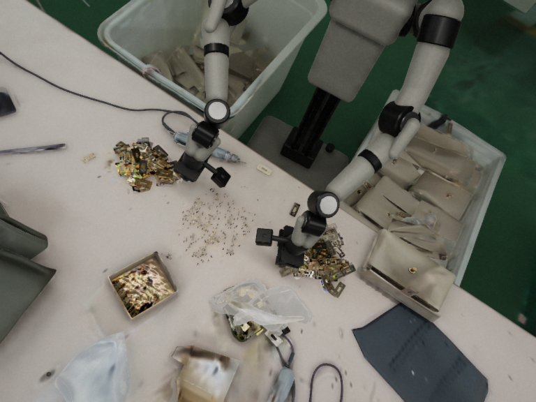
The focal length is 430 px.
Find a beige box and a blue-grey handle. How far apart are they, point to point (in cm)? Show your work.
Beige box: at (399, 264), depth ≈ 124.8 cm
Blue-grey handle: at (280, 390), depth ≈ 105.5 cm
Difference in the image plane ≈ 44.7 cm
Depth difference = 124.8 - 105.5 = 19.3 cm
Distance = √(difference in the image plane² + depth difference²) = √(44.7² + 19.3²) = 48.7 cm
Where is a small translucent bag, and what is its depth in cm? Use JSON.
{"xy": [100, 374], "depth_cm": 100.7}
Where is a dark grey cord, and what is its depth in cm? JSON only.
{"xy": [176, 111], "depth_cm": 133.0}
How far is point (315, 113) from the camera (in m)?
1.72
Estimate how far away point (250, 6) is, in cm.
216.8
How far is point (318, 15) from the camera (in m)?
1.93
